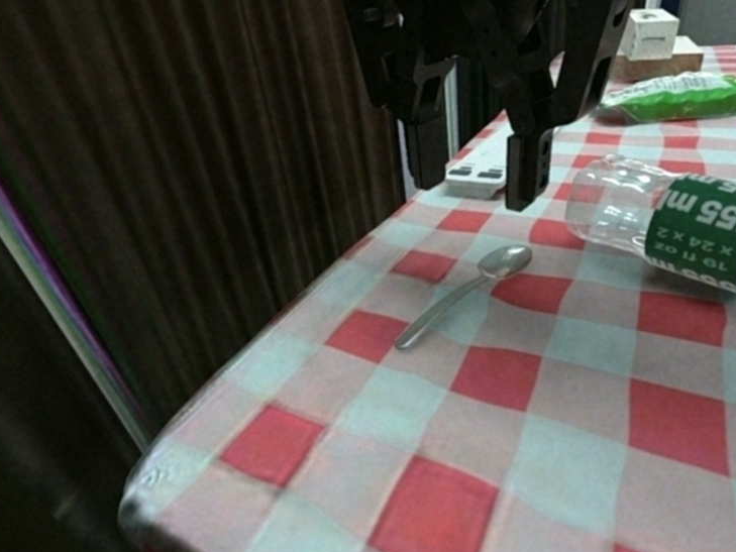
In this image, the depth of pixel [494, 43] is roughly 172 millimeters.
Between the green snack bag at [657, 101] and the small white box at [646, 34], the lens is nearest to the green snack bag.
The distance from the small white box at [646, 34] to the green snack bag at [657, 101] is 221 millimeters.
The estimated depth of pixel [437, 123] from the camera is 239 millimeters.
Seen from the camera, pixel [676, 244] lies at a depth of 238 millimeters.
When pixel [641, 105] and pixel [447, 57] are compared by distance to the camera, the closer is pixel [447, 57].
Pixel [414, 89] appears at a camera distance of 217 millimeters.
